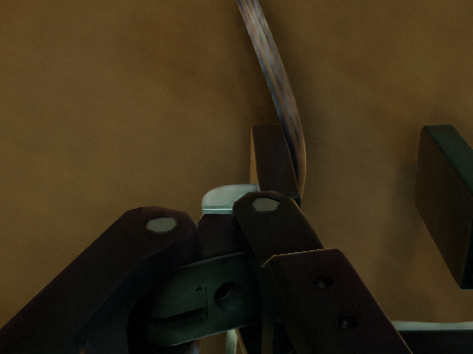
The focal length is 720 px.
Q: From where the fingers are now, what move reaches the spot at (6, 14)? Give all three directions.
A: left: 81 millimetres, up: 34 millimetres, forward: 10 millimetres
